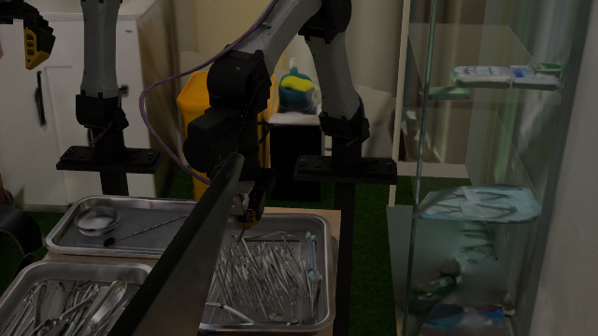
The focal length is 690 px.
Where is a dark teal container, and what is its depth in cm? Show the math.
Pixel: (298, 94)
Edges: (296, 61), (296, 114)
Size in the image = 114 − 61 = 53 px
True size ≈ 21.0 cm
Distance from the camera = focal length × true size / size in the image = 690 × 21.0 / 53 = 273.4 cm
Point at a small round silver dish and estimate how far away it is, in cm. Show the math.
Pixel: (95, 222)
Edges: (74, 221), (119, 221)
Size in the image = 119 − 74 = 45 px
True size ≈ 8.0 cm
Distance from the camera = focal length × true size / size in the image = 690 × 8.0 / 45 = 122.7 cm
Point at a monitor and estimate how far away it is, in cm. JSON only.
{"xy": [184, 284], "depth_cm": 61.2}
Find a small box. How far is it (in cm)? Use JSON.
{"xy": [523, 80], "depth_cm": 166.1}
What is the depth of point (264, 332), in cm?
96.8
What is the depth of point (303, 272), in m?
1.115
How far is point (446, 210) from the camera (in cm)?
186.2
